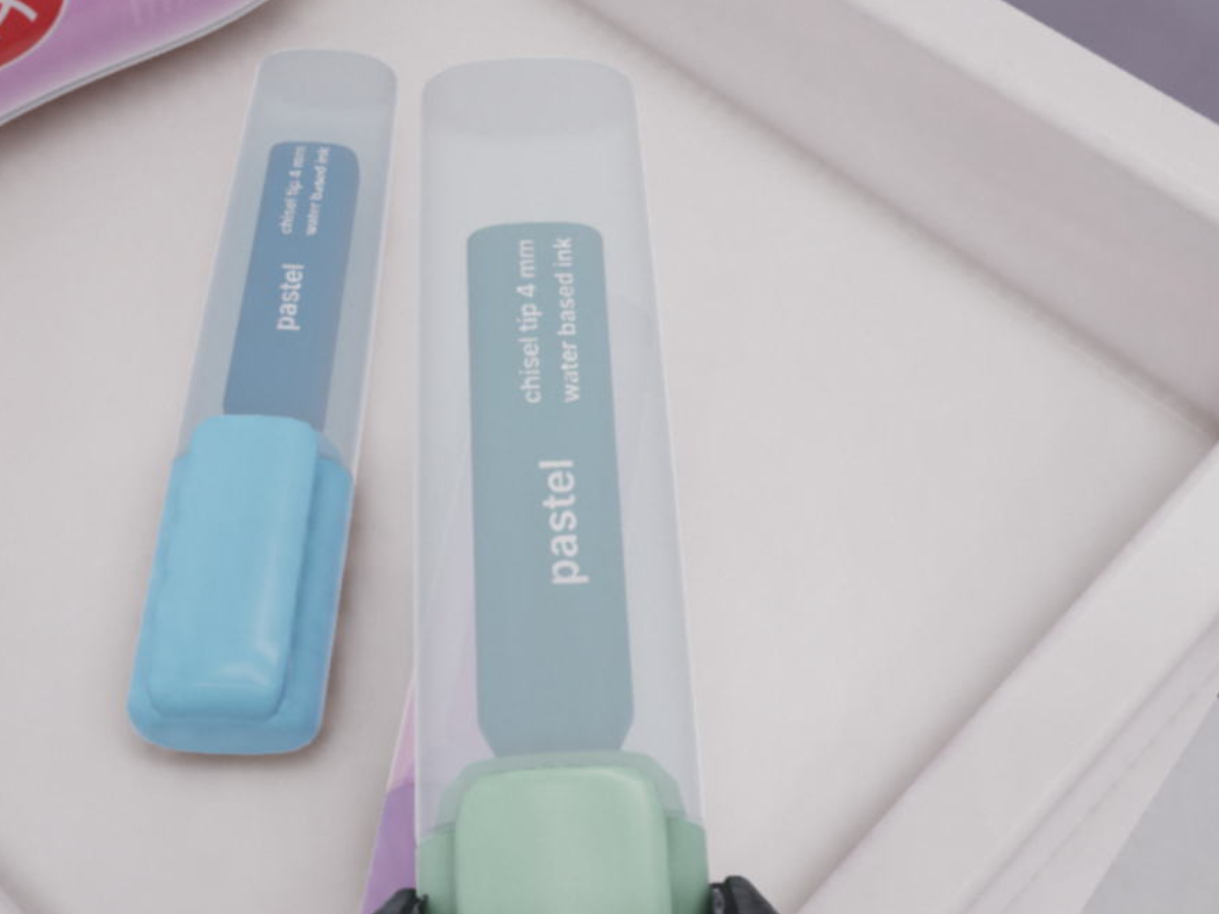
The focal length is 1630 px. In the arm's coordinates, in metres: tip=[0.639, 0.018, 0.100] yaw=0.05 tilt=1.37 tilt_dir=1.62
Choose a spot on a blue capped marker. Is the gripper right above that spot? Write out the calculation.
Blue capped marker: pixel (295, 184)
Going straight down, the gripper lands at: (565, 889)
Gap right in the picture ≈ -0.040 m
Gap up in the picture ≈ 0.129 m
Picture right, in the arm's axes = (cos(yaw), sin(yaw)) = (cos(0.05), sin(0.05)) = (0.999, 0.050)
Picture up, in the arm's axes = (-sin(yaw), cos(yaw)) = (-0.050, 0.999)
Move = gap right * picture right + gap up * picture up = -0.040 * (0.999, 0.050) + 0.129 * (-0.050, 0.999) = (-0.046, 0.127) m
New position = tip + move = (0.639, 0.018) + (-0.046, 0.127) = (0.593, 0.145) m
Length of the move = sqrt((-0.046)^2 + 0.127^2) = 0.135 m
Lined up (within 0.02 m)? 0.135 >= 0.02, so no
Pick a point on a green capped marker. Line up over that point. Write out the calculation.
Green capped marker: pixel (513, 235)
Going straight down, the gripper lands at: (565, 889)
Gap right in the picture ≈ -0.003 m
Gap up in the picture ≈ 0.058 m
Picture right, in the arm's axes = (cos(yaw), sin(yaw)) = (cos(0.05), sin(0.05)) = (0.999, 0.050)
Picture up, in the arm's axes = (-sin(yaw), cos(yaw)) = (-0.050, 0.999)
Move = gap right * picture right + gap up * picture up = -0.003 * (0.999, 0.050) + 0.058 * (-0.050, 0.999) = (-0.006, 0.058) m
New position = tip + move = (0.639, 0.018) + (-0.006, 0.058) = (0.633, 0.076) m
Length of the move = sqrt((-0.006)^2 + 0.058^2) = 0.058 m
Lined up before the move (within 0.02 m)? 0.058 >= 0.02, so no
